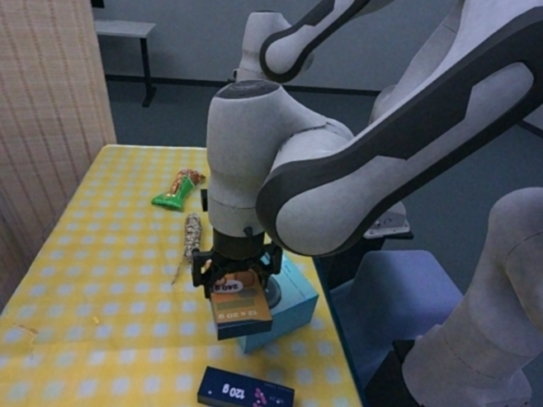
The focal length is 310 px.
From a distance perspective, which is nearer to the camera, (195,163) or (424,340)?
(424,340)

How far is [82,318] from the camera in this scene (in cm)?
62.2

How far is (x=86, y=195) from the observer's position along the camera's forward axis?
948 millimetres

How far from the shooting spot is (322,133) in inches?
12.78

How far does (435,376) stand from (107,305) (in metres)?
0.646

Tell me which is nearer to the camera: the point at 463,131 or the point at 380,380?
the point at 463,131

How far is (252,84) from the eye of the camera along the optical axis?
1.109ft

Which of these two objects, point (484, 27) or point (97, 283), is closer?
point (484, 27)

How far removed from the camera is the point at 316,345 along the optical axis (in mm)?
642

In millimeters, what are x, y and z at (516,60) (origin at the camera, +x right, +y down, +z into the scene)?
(154, -90, 211)

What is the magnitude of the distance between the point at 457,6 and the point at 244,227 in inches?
25.47

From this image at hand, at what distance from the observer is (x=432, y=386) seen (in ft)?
1.801

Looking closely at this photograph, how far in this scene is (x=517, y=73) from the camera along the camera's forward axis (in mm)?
214

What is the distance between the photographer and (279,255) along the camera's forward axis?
0.488m

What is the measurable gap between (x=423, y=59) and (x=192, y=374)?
795mm

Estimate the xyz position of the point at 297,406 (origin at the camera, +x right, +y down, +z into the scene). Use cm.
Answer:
(4.4, 35.6, 54.4)

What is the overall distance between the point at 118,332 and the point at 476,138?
0.661m

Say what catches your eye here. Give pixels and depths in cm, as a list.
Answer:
- speckled rope (191,243): 77.6 cm
- snack bag (193,178): 102.8 cm
- dark blue carton (218,390): 51.3 cm
